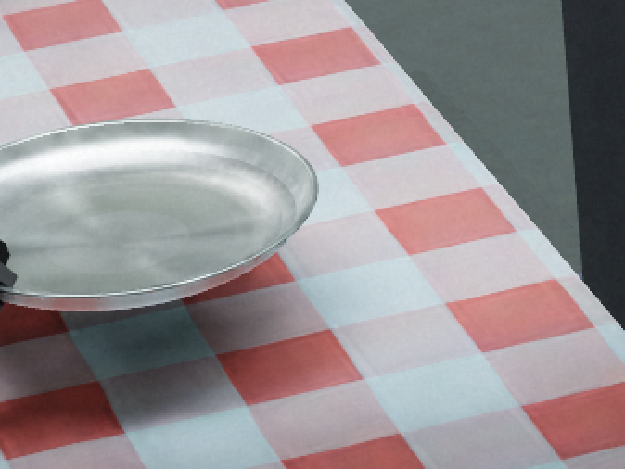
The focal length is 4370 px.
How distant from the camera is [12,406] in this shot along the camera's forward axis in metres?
1.45

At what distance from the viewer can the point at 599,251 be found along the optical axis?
1908 millimetres

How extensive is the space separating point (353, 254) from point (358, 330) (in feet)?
0.19

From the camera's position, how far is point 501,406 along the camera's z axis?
1.41m

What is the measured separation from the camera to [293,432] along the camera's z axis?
1.41m

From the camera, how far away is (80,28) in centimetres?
173.0

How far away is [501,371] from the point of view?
1435 mm

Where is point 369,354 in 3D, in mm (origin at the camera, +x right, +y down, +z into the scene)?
(19, 40, 1455)

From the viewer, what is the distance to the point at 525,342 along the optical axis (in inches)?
57.19

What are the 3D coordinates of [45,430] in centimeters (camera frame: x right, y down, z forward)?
(-8.7, 6.4, 142.9)

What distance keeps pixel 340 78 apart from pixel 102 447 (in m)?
0.29

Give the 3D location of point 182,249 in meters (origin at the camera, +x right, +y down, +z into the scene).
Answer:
(-0.043, 0.005, 1.459)

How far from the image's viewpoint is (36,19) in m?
1.74

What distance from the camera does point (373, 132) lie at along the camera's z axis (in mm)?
1615
